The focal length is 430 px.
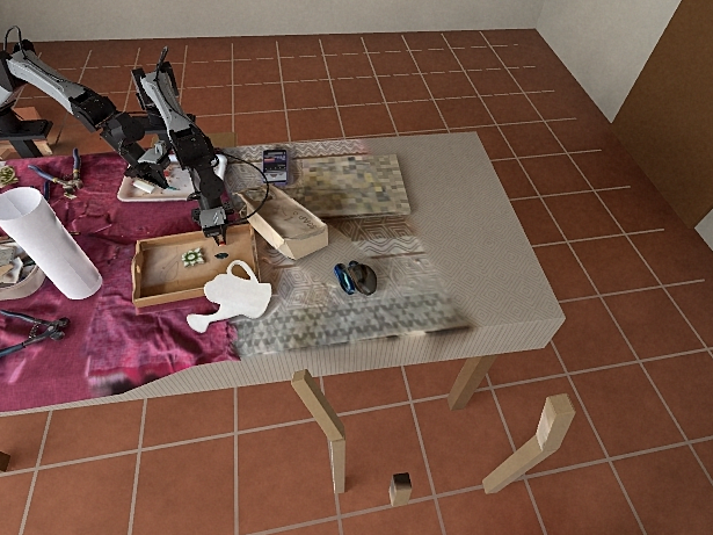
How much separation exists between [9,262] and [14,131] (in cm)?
59.8

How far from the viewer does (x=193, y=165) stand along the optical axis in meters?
1.023

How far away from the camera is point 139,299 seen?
3.376ft

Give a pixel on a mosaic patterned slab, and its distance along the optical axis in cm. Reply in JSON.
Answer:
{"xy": [326, 187], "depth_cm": 129.1}

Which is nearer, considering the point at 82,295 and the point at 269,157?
the point at 82,295

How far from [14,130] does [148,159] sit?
0.609 m

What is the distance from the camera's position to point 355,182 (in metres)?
1.307

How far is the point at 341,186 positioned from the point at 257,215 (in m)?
0.291

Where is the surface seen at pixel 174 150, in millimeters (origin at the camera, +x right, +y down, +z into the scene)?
(-421, -270, 1007)

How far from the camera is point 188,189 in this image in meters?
1.280

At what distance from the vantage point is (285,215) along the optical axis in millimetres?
1149

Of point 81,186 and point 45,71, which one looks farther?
point 81,186

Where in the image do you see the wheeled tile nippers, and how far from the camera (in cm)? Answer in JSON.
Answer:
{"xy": [56, 335], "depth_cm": 98.5}

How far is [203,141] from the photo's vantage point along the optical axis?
3.341ft

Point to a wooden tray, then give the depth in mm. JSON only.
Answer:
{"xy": [162, 262], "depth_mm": 1121}

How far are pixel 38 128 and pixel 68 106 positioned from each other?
17.64 inches

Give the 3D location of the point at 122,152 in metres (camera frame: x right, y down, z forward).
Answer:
(-0.605, -0.296, 1.129)

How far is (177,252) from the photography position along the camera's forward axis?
1.143m

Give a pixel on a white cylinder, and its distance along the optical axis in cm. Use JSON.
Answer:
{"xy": [71, 267], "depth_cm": 98.3}

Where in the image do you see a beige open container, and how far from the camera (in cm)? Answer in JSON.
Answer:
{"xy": [293, 224], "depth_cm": 112.0}

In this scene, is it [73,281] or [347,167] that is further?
[347,167]

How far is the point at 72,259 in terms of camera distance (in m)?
0.977
